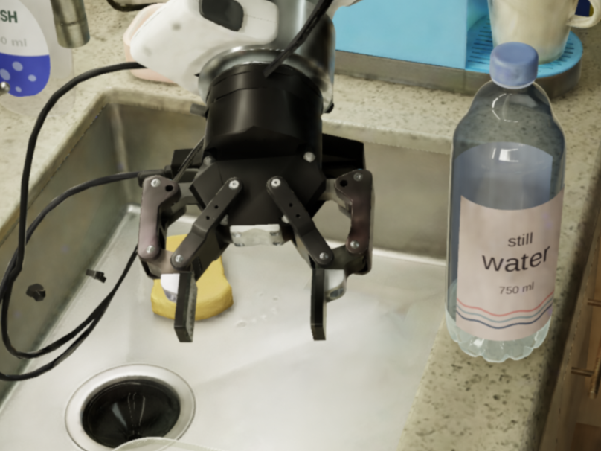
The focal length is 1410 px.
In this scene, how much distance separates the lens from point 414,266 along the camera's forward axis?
138.6cm

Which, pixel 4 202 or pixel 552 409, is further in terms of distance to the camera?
pixel 552 409

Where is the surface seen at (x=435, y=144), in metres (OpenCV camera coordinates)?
(0.125, -0.075, 1.299)

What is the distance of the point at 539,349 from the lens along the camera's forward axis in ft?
3.519

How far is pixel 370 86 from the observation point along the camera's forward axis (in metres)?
1.361

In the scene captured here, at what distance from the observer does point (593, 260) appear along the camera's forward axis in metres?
1.830

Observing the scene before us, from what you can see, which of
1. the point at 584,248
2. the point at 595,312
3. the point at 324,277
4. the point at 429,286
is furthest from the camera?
the point at 595,312

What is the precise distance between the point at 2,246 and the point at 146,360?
7.11 inches

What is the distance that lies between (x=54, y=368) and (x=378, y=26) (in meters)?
0.440

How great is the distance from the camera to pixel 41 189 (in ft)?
4.207

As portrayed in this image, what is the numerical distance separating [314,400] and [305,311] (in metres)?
0.117

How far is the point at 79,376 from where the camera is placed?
4.257 ft

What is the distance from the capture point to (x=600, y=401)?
2096 mm

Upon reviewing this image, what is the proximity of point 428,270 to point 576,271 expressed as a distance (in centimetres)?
25.4

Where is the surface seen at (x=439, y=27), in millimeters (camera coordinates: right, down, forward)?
(129, -184, 1304)

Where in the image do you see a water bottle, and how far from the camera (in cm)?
[512,132], 93.5 cm

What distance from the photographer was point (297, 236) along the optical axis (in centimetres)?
83.8

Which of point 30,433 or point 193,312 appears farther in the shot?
point 30,433
